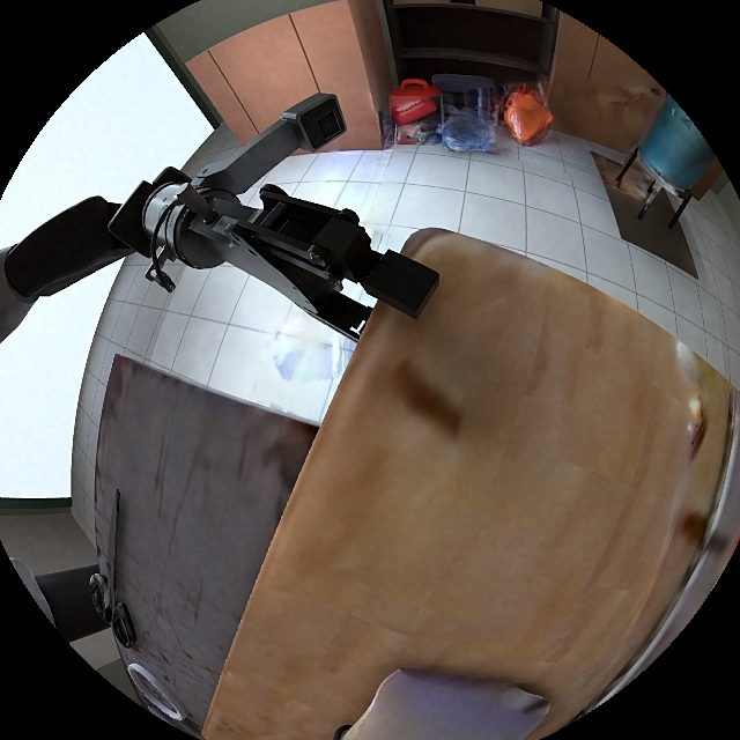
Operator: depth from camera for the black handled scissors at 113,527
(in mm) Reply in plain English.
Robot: The distance from the camera to the black handled scissors at 113,527 is 124 millimetres.
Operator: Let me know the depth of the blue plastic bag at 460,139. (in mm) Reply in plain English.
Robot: The blue plastic bag at 460,139 is at a depth of 1081 millimetres.
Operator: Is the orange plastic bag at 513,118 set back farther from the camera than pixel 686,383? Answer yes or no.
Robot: yes
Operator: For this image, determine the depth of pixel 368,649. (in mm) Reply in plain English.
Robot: Pixel 368,649 is at a depth of 79 millimetres.
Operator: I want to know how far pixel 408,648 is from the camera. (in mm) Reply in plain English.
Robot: The camera depth at pixel 408,648 is 76 millimetres.
